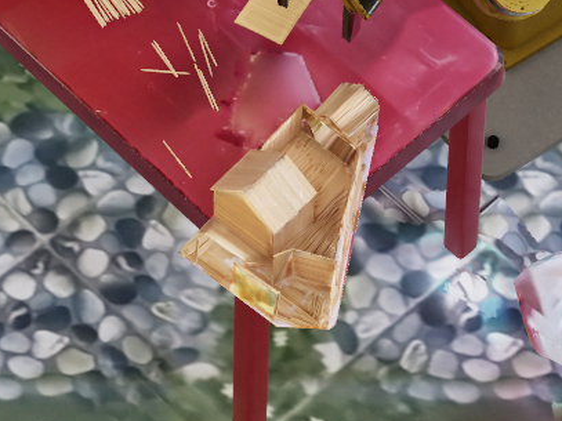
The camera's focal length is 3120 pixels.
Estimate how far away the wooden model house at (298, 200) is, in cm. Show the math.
Actual size ≈ 18.1 cm
Edge pixels: (215, 182), (358, 213)
Size in the image = √((358 − 215)² + (213 − 182)²) = 146 px
Distance from the camera = focal length × actual size / size in the image = 3120 × 18.1 / 146 = 386.8 cm
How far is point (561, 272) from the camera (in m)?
4.050
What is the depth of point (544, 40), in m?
4.299
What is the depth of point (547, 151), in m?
4.233
